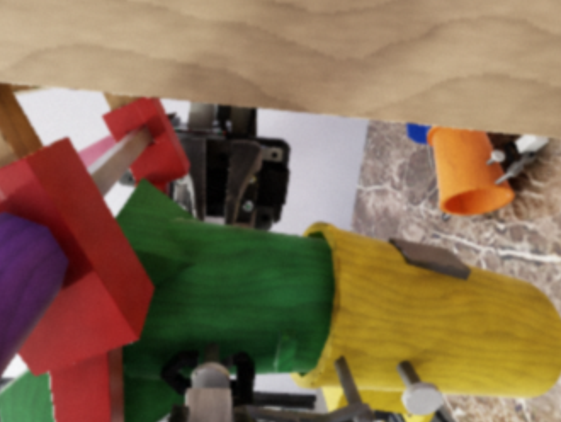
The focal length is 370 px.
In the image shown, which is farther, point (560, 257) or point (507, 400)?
point (507, 400)

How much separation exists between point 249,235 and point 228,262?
1.6 cm

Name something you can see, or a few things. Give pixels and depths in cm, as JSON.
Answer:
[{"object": "bracket", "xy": [123, 288], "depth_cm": 6.9}]

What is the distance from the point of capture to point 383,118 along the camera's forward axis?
2.47 inches

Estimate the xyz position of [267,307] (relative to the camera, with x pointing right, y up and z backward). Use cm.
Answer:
(-0.5, -3.0, -11.8)

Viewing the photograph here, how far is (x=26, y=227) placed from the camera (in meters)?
0.05

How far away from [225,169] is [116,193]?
53.2cm

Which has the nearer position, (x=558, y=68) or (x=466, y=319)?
(x=558, y=68)

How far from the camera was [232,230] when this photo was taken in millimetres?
133

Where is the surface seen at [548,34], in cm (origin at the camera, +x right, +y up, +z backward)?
(4.0, 2.7, -6.2)

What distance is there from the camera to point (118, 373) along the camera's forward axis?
92 millimetres

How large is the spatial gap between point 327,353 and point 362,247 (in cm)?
3.8

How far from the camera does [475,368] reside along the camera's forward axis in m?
0.14

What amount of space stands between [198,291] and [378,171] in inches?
23.38

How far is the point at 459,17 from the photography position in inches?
2.30

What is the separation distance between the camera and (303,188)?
0.77m

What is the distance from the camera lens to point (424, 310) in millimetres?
129

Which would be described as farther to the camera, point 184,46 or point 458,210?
point 458,210
